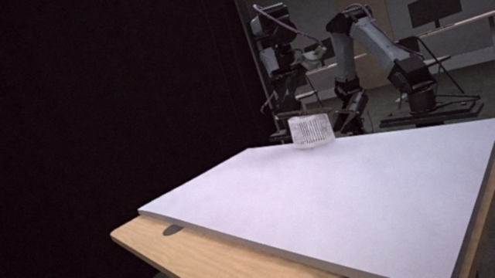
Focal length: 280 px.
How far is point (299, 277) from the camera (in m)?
0.367
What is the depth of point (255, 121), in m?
2.198
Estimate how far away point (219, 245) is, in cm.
51.9
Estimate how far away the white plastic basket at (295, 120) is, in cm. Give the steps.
Physical size ≈ 13.6 cm
Opposite edges: (291, 135), (331, 125)
Apparent size = √((331 - 291)² + (135 - 125)²) = 41 px
Depth = focal length × physical size / apparent size = 280 × 13.6 / 41 = 92.9 cm
